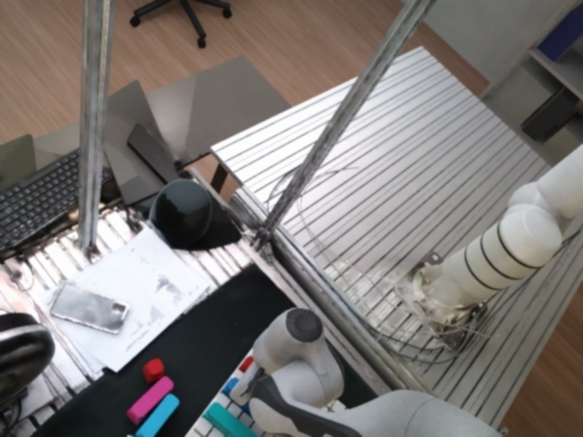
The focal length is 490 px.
(1) Please tell me the depth of the smartphone at (87, 315) as seen from the camera.
Solution: around 107 cm
(2) Please tell me the depth of the dark angular slab at (143, 139) as seen from the camera.
Solution: around 135 cm
(3) Please tell me the depth of the dark rounded dome at (185, 229) as seen from the camera.
Solution: around 120 cm
(4) Please tell me the depth of the printed paper at (131, 281) as seen from the camera.
Solution: around 115 cm
(5) Please tell me the depth of the spot at pixel (367, 250) as seen from the camera.
Solution: around 138 cm
(6) Please tell me the depth of the loose paper sheet at (51, 289) as seen from the camera.
Solution: around 108 cm
(7) Camera distance of the spot at pixel (264, 212)?
Solution: around 132 cm
